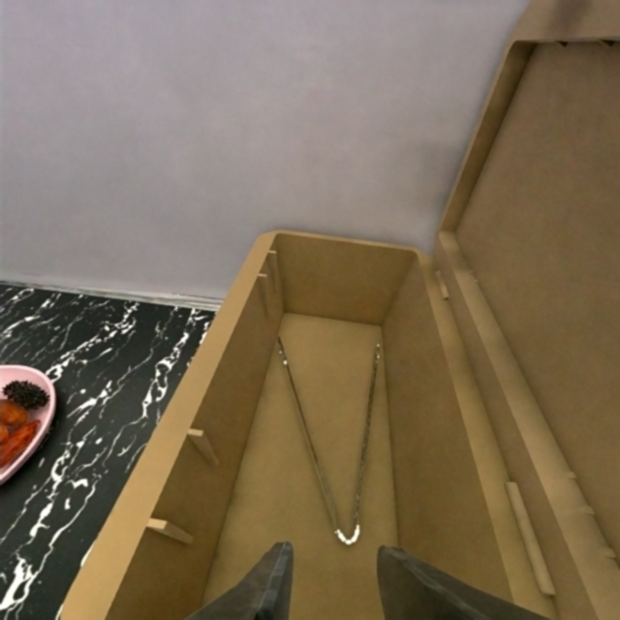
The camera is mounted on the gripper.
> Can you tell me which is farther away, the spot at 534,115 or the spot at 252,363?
The spot at 252,363
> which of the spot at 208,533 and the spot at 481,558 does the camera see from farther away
The spot at 208,533
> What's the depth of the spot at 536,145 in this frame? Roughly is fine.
24 cm
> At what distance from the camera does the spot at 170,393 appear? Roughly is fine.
41 cm
